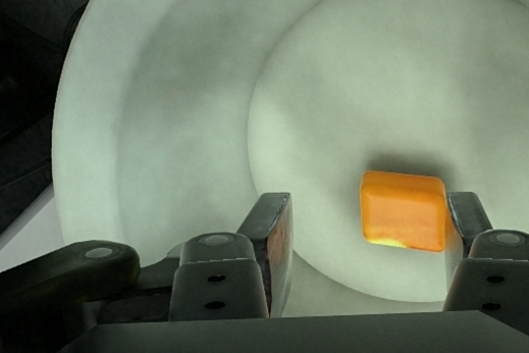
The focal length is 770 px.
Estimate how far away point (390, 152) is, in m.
0.196
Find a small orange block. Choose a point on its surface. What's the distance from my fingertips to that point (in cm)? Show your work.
Where the fingertips would meet: at (365, 234), depth ≈ 17.7 cm
Small orange block: at (387, 211), depth ≈ 18.7 cm
Forward = object depth − fingertip depth = 18.7 − 17.7 = 1.0 cm
Right of the fingertips ≈ 0.5 cm
Down from the fingertips ≈ -0.4 cm
Straight-line distance = √(forward² + right² + down²) = √(1.0² + 0.5² + (-0.4)²) = 1.2 cm
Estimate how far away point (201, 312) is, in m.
0.090
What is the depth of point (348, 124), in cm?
19.5
